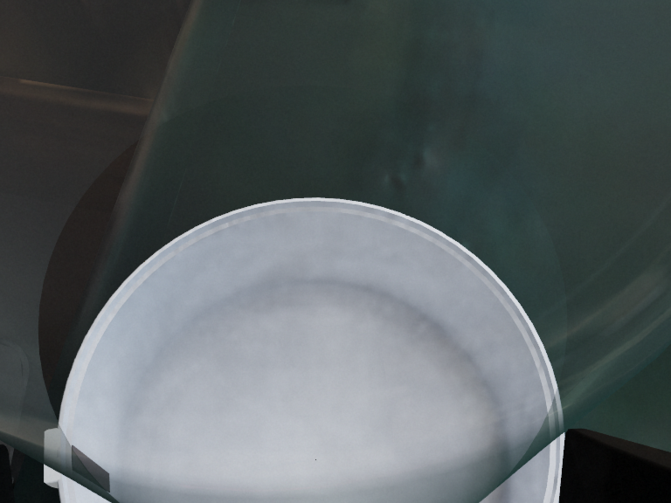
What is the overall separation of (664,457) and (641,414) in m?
0.270

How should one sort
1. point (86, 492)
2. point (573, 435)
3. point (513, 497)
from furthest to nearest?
1. point (513, 497)
2. point (86, 492)
3. point (573, 435)

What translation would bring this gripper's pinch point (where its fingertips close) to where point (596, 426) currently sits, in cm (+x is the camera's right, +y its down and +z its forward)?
(12.4, 4.5, 21.5)

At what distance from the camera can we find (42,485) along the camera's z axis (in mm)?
309

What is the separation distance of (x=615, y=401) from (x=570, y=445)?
24.7cm

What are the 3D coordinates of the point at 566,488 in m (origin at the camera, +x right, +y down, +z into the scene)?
(0.033, 0.034, 0.104)

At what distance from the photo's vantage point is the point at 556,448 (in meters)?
0.241

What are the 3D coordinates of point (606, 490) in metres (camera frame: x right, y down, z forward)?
(0.033, 0.029, 0.089)

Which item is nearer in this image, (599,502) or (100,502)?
(599,502)

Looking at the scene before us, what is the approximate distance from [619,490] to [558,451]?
16.4cm

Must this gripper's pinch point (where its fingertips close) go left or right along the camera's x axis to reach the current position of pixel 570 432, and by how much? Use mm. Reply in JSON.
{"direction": "right", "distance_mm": 41}

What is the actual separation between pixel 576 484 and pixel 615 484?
15 millimetres

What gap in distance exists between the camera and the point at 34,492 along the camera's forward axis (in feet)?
1.009

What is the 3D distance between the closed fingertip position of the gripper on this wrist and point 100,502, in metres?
0.187

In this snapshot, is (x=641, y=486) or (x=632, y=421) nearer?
(x=641, y=486)

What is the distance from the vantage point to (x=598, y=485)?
91 millimetres

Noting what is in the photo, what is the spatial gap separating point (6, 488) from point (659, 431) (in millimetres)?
292

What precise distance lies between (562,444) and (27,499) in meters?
0.220

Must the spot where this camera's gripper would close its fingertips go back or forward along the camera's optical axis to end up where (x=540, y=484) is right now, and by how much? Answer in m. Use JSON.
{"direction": "forward", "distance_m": 0.144}

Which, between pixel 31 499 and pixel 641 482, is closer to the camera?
pixel 641 482

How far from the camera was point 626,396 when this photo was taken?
1.079 ft

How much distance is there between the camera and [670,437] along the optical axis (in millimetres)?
320

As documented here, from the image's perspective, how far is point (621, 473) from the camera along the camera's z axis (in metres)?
0.084

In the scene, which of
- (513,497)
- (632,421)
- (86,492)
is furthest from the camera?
(632,421)

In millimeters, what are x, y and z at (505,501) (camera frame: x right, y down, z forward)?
(69, 102, 295)

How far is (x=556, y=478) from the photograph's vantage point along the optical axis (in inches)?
9.28

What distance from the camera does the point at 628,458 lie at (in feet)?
0.271
